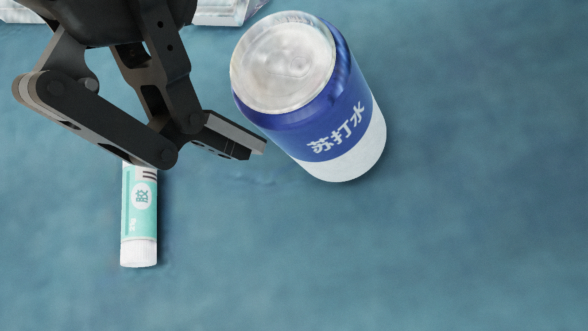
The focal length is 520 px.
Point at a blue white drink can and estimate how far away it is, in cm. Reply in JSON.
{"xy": [295, 83], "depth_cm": 24.5}
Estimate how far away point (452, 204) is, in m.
0.318
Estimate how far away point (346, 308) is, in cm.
32.2
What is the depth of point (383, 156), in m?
0.342
